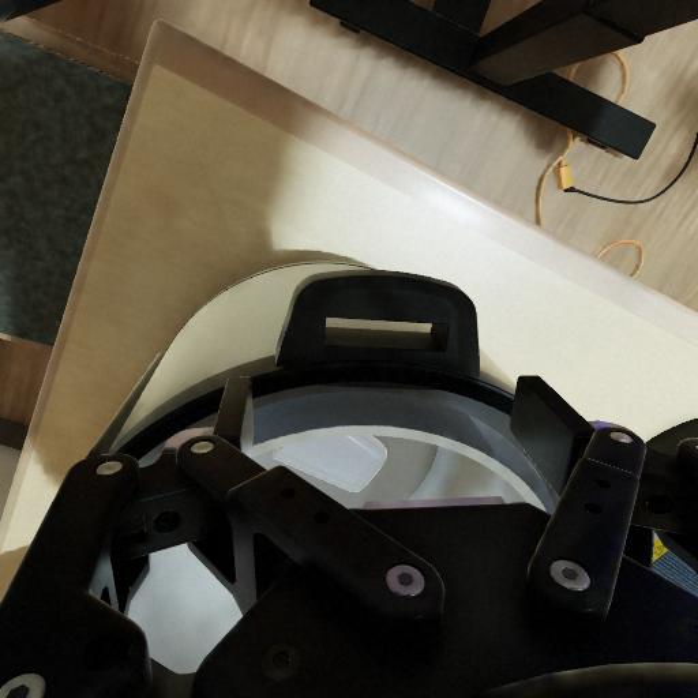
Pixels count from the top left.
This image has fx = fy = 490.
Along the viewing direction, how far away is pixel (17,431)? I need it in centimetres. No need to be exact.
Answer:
118 cm
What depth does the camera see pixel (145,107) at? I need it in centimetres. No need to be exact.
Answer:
34 cm
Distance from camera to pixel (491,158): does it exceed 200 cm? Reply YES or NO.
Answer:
NO
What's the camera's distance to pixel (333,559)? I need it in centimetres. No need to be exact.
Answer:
7 cm
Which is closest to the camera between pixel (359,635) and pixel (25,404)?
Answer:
pixel (359,635)
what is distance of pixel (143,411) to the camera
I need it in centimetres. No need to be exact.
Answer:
22 cm
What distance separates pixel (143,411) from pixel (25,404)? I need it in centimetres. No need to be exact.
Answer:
121 cm
